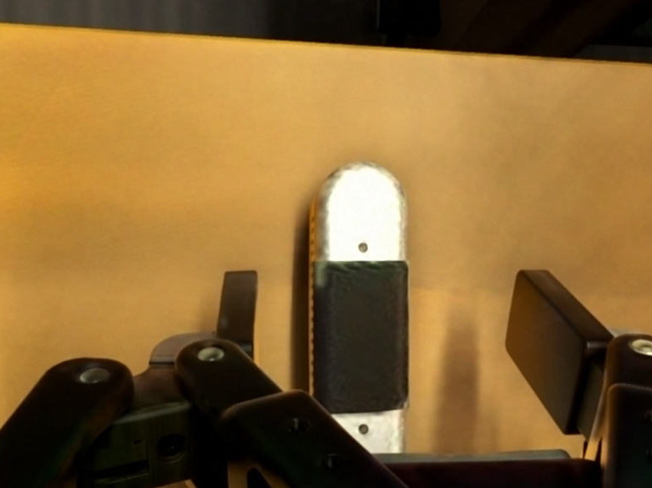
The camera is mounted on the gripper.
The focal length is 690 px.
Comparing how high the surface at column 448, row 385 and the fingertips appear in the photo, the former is lower.
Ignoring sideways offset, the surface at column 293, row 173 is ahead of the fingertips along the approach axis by 4 cm.
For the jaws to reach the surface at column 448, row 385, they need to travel 2 cm right, 3 cm down and 1 cm forward.
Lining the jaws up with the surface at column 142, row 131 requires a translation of 6 cm left and 3 cm up.
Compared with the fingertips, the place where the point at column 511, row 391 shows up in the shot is lower.
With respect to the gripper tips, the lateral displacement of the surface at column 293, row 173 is 2 cm left.
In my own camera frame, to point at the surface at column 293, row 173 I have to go up.
